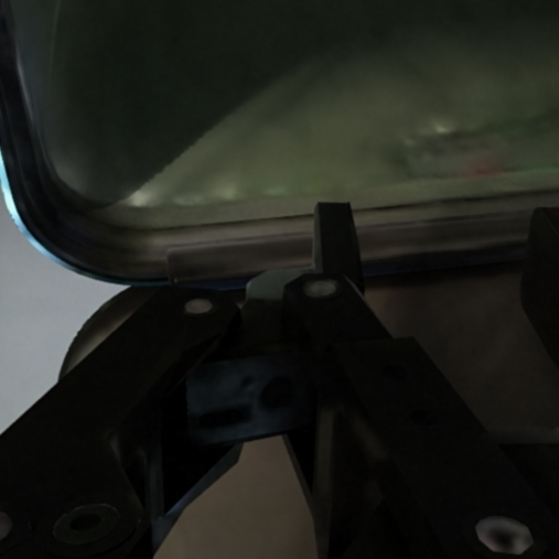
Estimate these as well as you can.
**Please determine whether the spot at (421, 32) is closer to the camera than the spot at (377, 179). Yes or no?**
No.

**Which has the larger distance to the camera, the spot at (58, 137) or the spot at (216, 472)?**
The spot at (58, 137).

**What depth would a depth sensor at the camera report for the spot at (202, 261)?**
Roughly 0.225 metres.

**Of the spot at (180, 343) and the spot at (500, 172), which lies nearer to the camera?**
The spot at (180, 343).

**Determine the distance from the spot at (377, 179) to the spot at (421, 32).**
Roughly 0.079 metres.

**Measure how far the spot at (500, 172) and the spot at (216, 472) are from each other.**
Roughly 0.162 metres.

